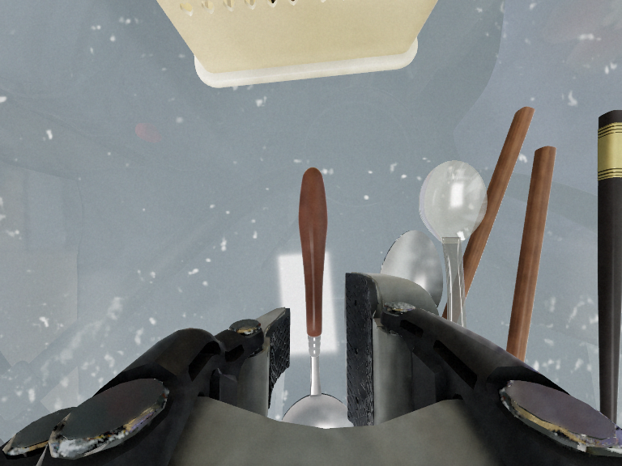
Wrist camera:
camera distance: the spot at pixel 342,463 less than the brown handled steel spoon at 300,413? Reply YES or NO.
YES.
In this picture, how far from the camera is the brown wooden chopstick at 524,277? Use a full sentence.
The depth of the brown wooden chopstick at 524,277 is 0.110 meters.
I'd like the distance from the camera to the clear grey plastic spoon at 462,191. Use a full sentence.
The distance between the lens and the clear grey plastic spoon at 462,191 is 0.113 meters.
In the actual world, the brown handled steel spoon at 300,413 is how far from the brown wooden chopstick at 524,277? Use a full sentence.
The brown handled steel spoon at 300,413 and the brown wooden chopstick at 524,277 sit about 0.147 meters from each other.
